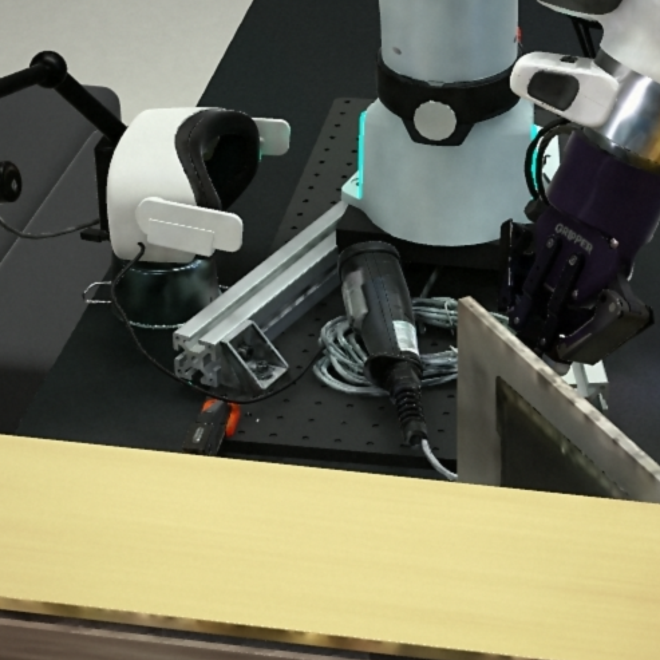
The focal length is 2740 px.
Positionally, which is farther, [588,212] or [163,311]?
[163,311]

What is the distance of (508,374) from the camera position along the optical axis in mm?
1715

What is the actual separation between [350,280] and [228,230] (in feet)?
0.39

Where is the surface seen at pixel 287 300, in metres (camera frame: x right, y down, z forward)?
(-0.035, -0.024, 2.219)

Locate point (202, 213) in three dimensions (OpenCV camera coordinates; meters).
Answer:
(-0.100, -0.091, 2.145)

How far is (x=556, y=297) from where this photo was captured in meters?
1.73

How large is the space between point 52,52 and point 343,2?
510 millimetres

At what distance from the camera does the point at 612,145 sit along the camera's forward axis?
169.8cm

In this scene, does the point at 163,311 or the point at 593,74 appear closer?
the point at 593,74

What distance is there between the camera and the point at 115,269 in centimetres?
226.1

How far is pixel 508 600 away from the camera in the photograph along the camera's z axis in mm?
1450

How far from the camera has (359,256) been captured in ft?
7.29

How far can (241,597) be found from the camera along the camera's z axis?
4.780ft

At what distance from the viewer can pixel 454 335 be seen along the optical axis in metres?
2.22

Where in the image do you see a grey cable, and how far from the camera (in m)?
(370, 388), 2.136 m

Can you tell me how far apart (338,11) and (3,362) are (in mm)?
505

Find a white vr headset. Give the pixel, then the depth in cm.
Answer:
[198,147], 219.5 cm

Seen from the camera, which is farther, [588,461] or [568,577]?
[588,461]

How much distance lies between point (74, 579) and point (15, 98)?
2.02 m
